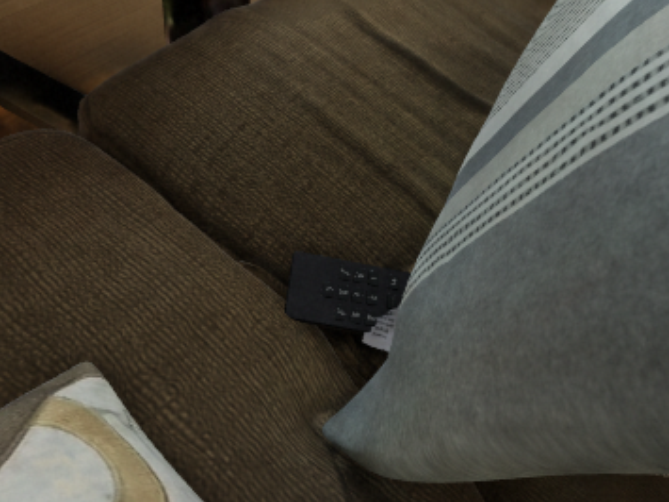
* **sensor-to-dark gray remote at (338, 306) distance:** 0.34 m
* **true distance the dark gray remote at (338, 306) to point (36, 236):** 0.18 m
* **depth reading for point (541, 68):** 0.27 m
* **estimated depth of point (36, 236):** 0.31 m
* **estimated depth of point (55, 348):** 0.28 m
